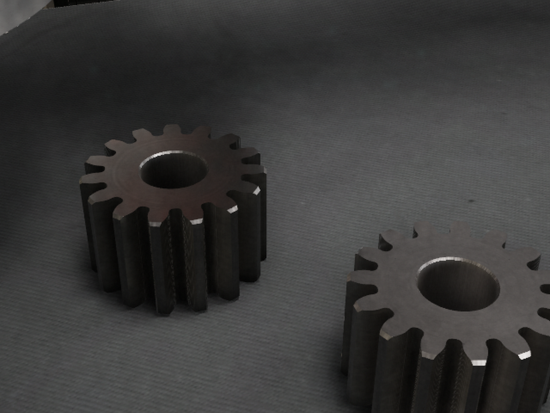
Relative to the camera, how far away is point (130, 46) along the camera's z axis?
1.021ft

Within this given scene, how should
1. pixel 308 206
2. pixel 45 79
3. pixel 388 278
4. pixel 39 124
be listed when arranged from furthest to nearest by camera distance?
pixel 45 79
pixel 39 124
pixel 308 206
pixel 388 278

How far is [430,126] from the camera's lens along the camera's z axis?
266 millimetres

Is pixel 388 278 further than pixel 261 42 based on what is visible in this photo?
No

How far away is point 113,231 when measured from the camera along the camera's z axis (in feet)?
0.634

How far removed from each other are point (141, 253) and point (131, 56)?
13.0cm

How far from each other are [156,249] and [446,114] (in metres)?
0.123

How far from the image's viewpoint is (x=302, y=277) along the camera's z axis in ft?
0.679

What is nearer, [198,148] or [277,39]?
[198,148]

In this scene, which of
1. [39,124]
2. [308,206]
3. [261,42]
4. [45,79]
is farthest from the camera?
[261,42]

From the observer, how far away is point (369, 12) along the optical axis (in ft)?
1.108

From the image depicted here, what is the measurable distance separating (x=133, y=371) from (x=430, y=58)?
0.563 ft

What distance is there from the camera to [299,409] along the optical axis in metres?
0.174

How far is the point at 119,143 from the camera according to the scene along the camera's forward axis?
20.7 centimetres

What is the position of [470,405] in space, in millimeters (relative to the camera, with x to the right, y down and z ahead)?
(35, 35, 155)

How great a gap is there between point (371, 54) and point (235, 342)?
15.0 cm

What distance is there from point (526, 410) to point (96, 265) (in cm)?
10.2

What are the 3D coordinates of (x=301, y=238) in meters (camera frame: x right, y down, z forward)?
(0.007, 0.008, 0.219)

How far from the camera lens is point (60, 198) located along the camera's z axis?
0.233 metres

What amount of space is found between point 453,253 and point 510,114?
0.113 m

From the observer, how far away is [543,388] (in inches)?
6.37

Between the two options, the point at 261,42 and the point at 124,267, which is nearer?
the point at 124,267

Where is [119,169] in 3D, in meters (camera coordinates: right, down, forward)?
(-0.035, -0.008, 0.198)
